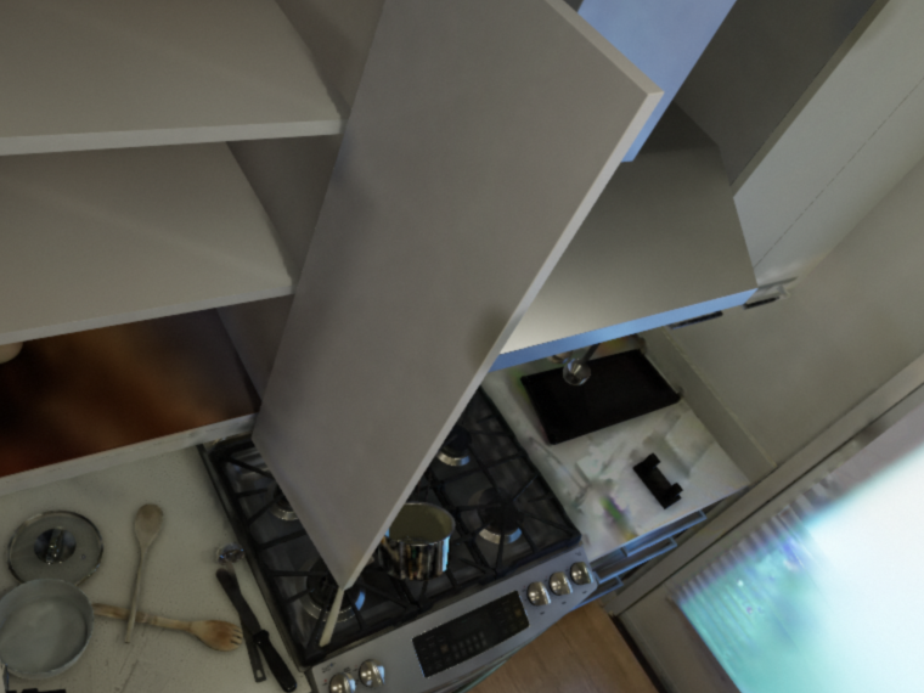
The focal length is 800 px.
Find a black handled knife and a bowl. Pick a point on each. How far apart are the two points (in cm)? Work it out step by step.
Black handled knife: pixel (238, 602), depth ≈ 164.2 cm
Bowl: pixel (54, 621), depth ≈ 151.4 cm
Gap in the image plane ≈ 32.4 cm
Depth gap = 164.2 - 151.4 = 12.8 cm
Distance = √(gap in the image plane² + depth gap²) = √(32.4² + 12.8²) = 34.8 cm
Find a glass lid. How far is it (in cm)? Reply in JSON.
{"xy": [72, 542], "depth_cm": 159.4}
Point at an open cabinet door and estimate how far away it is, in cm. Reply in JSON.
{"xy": [471, 32], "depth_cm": 67.8}
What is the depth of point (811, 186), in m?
1.62
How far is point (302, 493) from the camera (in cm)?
120.8
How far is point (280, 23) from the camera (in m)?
0.95
